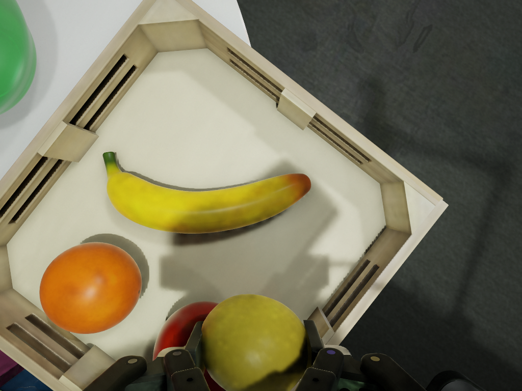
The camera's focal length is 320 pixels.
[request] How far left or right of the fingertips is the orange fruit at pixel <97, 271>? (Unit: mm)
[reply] 115 mm left
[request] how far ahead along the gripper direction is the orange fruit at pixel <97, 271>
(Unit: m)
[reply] About 0.035 m
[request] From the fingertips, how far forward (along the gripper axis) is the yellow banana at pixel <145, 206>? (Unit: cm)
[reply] About 5.7 cm
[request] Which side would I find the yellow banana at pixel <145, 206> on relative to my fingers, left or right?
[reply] Left
